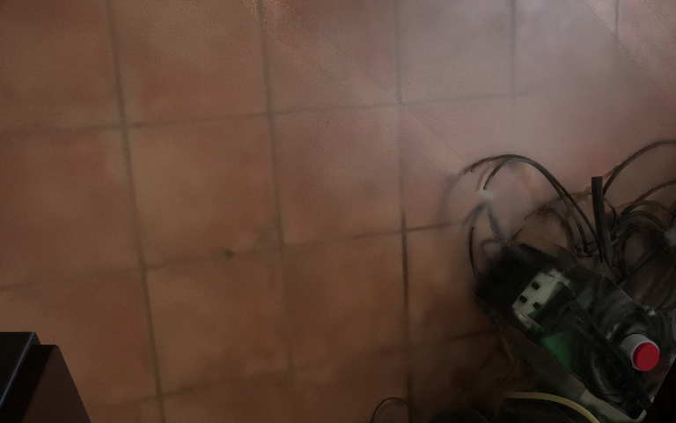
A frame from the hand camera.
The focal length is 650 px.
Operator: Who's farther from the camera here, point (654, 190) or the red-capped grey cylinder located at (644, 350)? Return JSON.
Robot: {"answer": "point (654, 190)"}
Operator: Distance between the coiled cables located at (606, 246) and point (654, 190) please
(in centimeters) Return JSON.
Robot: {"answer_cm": 33.4}
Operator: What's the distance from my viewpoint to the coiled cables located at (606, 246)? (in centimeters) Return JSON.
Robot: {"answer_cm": 164.0}
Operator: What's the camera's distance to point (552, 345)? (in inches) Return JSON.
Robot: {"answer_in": 58.2}
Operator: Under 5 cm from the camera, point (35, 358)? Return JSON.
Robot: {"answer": false}
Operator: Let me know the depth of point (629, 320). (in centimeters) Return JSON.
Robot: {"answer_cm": 152.1}
